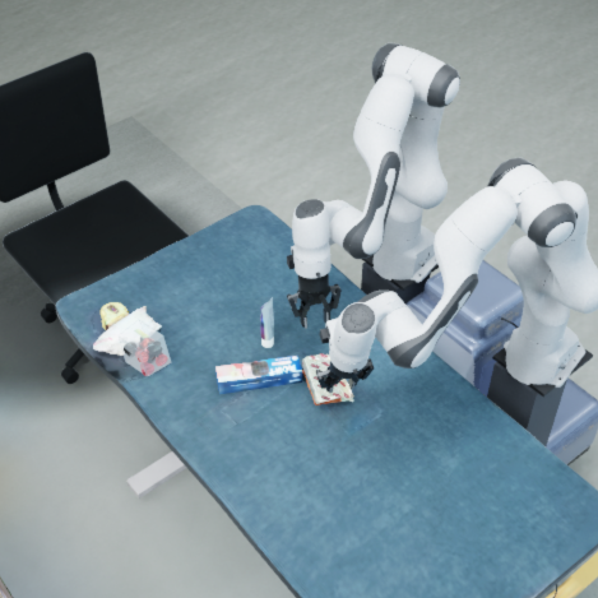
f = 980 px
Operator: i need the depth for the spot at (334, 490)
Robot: About 2.31 m.
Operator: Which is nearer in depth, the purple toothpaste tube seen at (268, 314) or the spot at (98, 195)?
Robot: The purple toothpaste tube seen at (268, 314).
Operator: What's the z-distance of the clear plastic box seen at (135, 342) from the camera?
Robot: About 2.47 m.
